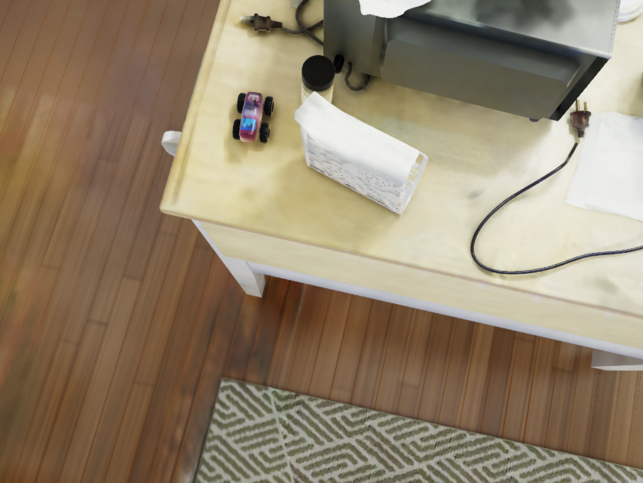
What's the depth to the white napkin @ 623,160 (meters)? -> 0.98 metres
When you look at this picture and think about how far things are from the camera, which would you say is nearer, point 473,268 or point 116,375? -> point 473,268
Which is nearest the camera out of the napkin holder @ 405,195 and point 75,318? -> the napkin holder @ 405,195
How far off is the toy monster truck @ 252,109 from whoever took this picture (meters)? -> 0.95 metres
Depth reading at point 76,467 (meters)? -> 1.74 metres
